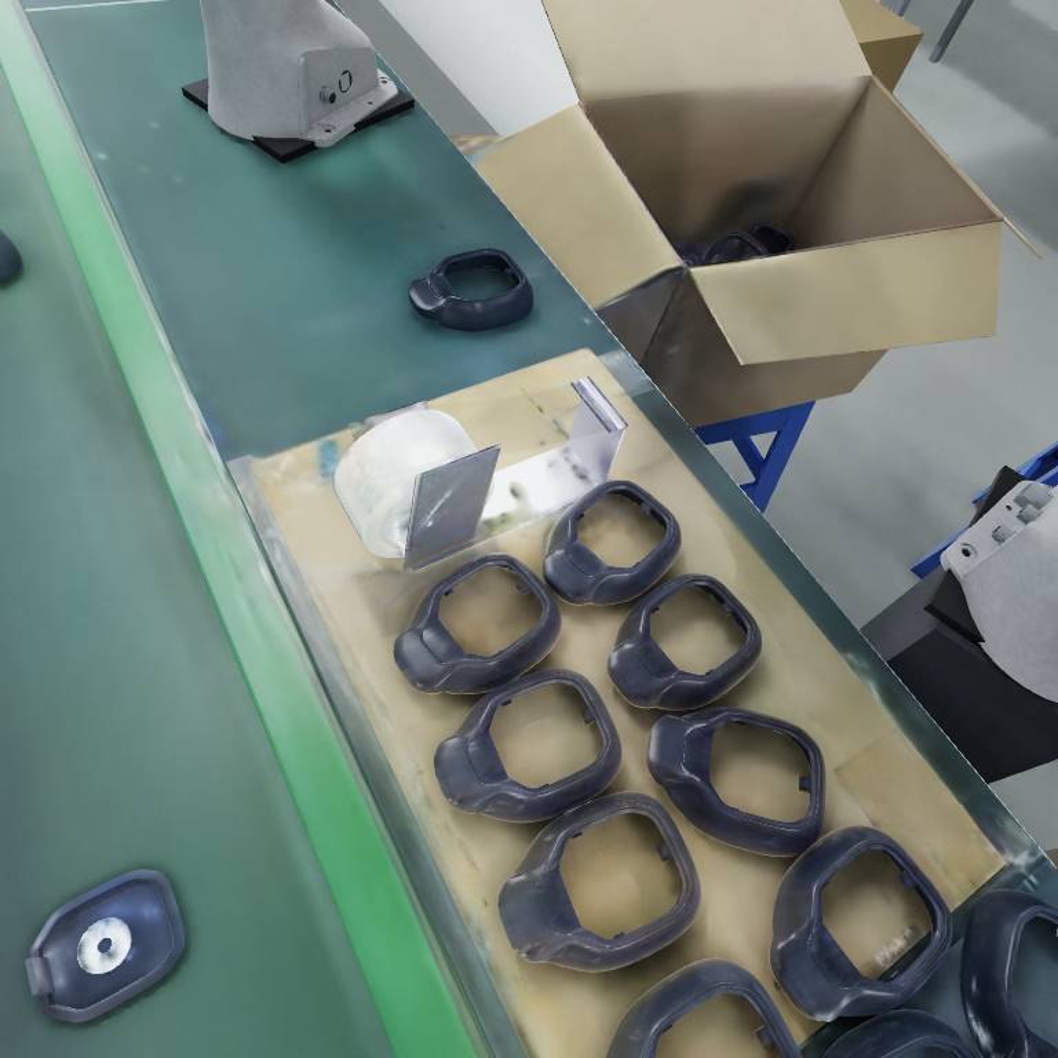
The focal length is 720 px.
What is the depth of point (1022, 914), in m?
0.438
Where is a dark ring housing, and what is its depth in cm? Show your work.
Pixel: (576, 586)
Opposite edges: (568, 508), (648, 588)
Size in the image = √((648 − 568)² + (588 − 508)²) = 113 px
Actual size ≈ 8.7 cm
Depth = focal length × actual size / size in the image = 720 × 8.7 / 113 = 55.4 cm
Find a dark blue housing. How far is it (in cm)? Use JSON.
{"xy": [981, 1002], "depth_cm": 42.1}
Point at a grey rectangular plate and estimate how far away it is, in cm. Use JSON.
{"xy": [449, 504], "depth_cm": 48.2}
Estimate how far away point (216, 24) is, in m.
0.719
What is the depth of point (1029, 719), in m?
0.577
